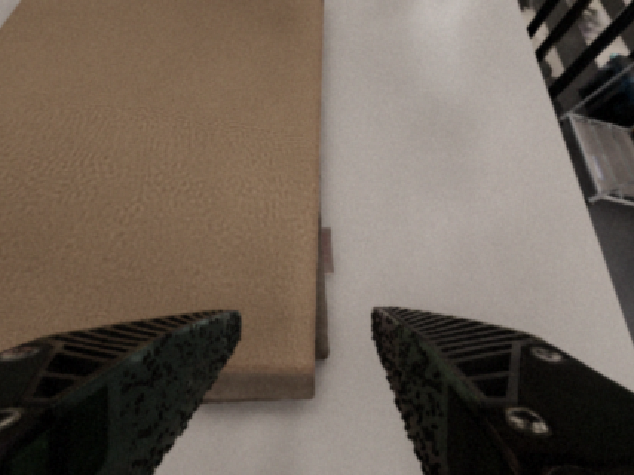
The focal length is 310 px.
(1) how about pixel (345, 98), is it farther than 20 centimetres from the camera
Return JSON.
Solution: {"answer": true}
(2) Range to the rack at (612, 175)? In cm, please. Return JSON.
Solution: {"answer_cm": 139.3}
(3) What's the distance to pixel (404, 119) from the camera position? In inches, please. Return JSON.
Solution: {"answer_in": 9.6}
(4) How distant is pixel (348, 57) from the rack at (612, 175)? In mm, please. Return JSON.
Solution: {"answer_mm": 1793}
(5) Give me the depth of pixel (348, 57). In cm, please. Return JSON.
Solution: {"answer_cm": 26.8}
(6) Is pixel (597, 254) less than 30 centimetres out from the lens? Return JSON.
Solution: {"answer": true}
